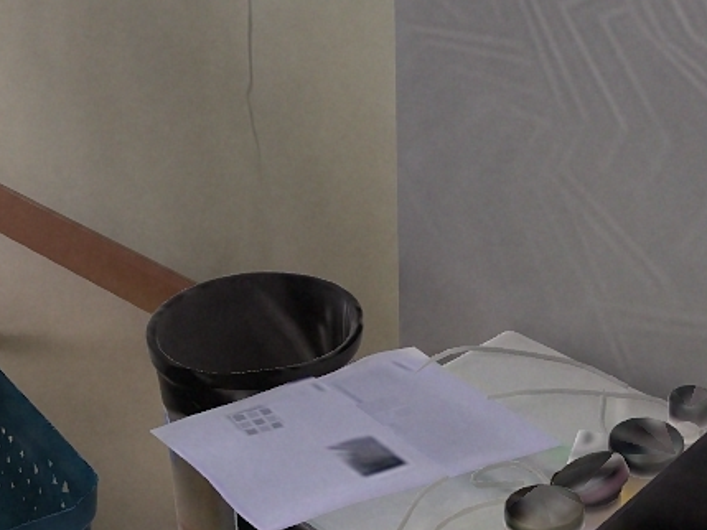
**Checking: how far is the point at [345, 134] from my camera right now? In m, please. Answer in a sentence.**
The depth at the point at [345, 134] is 1.89 metres.

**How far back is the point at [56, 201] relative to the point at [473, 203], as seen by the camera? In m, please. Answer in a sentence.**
Behind the point at [473, 203], at a greater camera distance, sits the point at [56, 201], by 0.77 metres.

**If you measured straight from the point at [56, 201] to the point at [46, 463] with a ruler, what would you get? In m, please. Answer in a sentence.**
The point at [56, 201] and the point at [46, 463] are 0.86 metres apart.

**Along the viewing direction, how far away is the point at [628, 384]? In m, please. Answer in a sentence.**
The depth at the point at [628, 384] is 1.63 metres.

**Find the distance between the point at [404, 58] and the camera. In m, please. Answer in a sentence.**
From the viewpoint of this photo, the point at [404, 58] is 1.70 metres away.

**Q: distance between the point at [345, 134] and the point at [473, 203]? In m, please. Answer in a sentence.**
Between the point at [345, 134] and the point at [473, 203], the distance is 0.25 metres.

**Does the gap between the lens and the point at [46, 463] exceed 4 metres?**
nope

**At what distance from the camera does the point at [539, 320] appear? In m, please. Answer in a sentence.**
The distance from the camera to the point at [539, 320] comes out to 1.70 metres.

